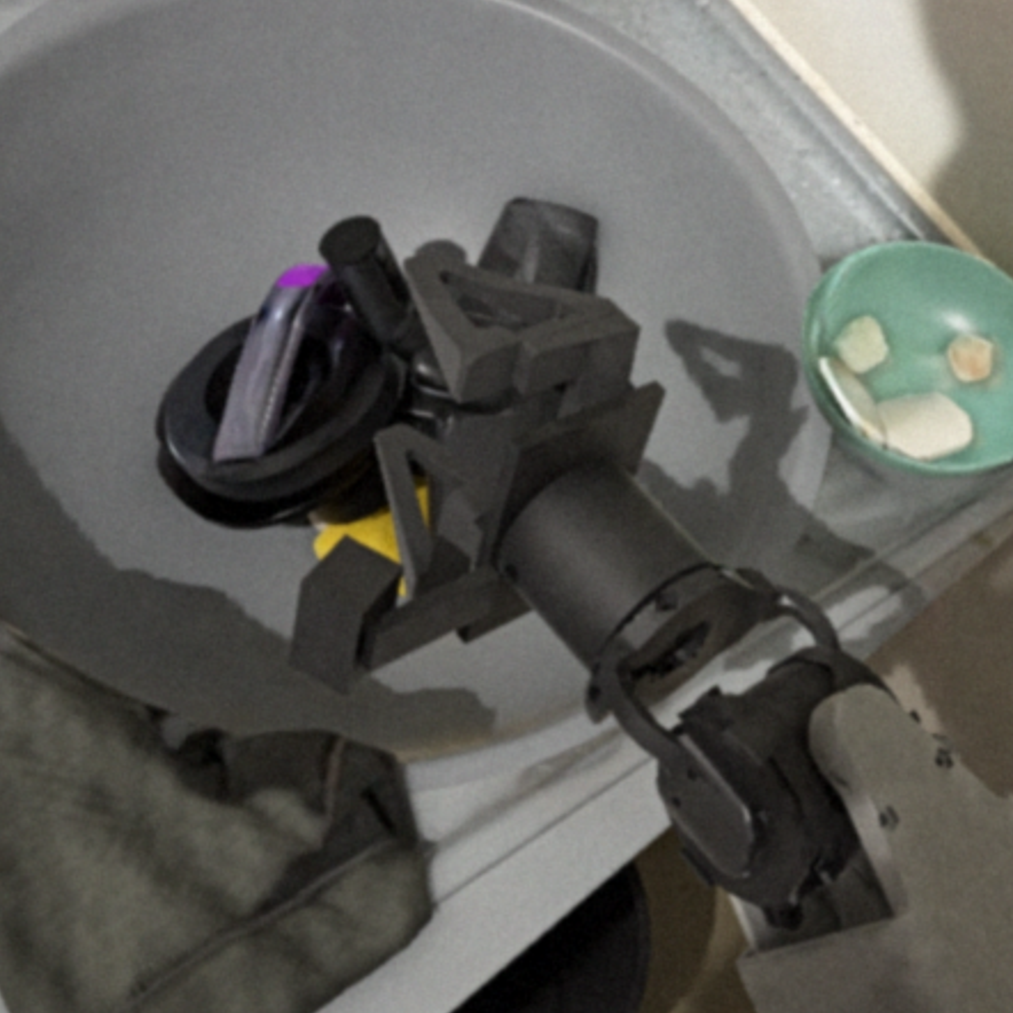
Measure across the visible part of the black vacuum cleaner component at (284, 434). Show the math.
Physical size ≈ 14.3 cm
Edges: (198, 515), (382, 344)
Size in pixels = √((382 − 198)² + (515 − 344)²) = 251 px
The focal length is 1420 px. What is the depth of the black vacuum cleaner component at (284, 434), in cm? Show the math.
Depth = focal length × physical size / size in pixels = 1420 × 14.3 / 251 = 80.9 cm
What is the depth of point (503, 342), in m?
0.465
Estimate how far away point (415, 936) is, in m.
0.564
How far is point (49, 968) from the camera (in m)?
0.545
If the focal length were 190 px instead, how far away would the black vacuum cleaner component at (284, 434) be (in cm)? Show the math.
Depth = focal length × physical size / size in pixels = 190 × 14.3 / 251 = 10.8 cm
